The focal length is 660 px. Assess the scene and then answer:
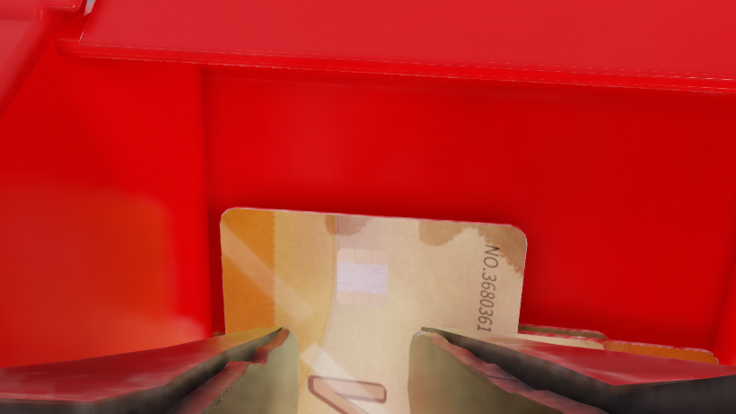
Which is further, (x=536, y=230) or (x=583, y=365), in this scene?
(x=536, y=230)

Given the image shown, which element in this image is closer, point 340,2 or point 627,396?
point 627,396

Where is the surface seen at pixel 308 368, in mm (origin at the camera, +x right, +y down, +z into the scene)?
(-11, 31, 127)

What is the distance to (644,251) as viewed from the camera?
4.73 inches

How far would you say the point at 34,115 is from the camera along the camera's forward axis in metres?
0.07

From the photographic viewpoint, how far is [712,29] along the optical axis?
0.07 m

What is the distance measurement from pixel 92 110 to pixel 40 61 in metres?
0.01

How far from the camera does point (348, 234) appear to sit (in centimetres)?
11.6

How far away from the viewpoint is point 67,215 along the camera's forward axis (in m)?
0.08

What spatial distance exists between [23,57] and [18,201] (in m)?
0.01

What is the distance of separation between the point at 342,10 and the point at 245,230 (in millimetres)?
56

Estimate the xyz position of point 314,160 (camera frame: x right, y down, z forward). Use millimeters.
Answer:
(-10, -9, 120)

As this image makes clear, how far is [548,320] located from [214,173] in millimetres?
69

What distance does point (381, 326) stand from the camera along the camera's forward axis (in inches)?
4.80

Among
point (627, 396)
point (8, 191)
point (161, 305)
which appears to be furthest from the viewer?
point (161, 305)

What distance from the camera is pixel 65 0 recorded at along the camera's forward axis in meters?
0.07

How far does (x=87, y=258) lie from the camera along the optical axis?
8.3 centimetres

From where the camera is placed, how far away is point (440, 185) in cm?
11.9

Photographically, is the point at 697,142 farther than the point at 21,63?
Yes

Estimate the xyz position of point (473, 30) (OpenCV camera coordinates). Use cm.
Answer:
(1.1, -1.9, 6.9)

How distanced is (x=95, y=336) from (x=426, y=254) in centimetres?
5.5

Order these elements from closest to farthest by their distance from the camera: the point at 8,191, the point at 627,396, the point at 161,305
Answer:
the point at 627,396, the point at 8,191, the point at 161,305

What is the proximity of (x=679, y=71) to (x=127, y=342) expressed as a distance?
8.1cm
